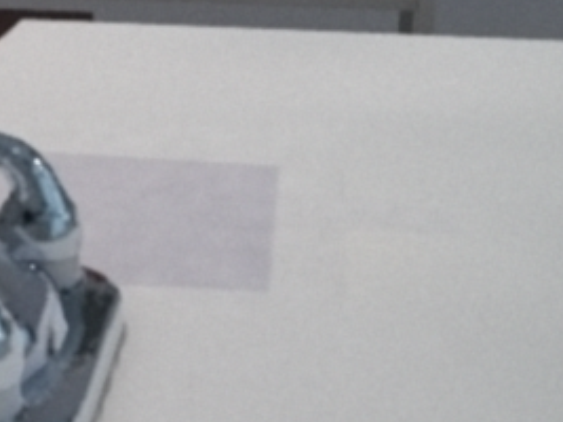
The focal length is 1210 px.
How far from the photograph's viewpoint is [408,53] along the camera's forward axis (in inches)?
34.24

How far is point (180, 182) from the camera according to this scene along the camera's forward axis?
58.2 centimetres

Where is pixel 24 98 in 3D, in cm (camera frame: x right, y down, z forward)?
(-15.3, -6.7, 71.7)

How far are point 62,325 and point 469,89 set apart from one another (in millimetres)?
446

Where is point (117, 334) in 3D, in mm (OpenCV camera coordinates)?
(-56, 42, 413)

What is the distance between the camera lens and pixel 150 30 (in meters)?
0.911

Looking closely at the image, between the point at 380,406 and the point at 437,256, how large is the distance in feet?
0.442

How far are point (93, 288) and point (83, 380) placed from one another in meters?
0.069

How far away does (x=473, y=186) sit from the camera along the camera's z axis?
23.57 inches

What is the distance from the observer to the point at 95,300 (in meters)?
0.419

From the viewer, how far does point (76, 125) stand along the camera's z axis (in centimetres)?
66.8

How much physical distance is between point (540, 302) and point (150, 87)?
0.352 meters

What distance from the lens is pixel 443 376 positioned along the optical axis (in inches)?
16.11

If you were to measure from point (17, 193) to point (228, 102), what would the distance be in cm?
32.5

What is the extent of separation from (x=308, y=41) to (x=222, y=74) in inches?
4.98

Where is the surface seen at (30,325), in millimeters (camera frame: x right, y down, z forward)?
(-77, 35, 368)

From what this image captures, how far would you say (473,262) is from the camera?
19.93 inches

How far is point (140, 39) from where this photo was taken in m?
0.882
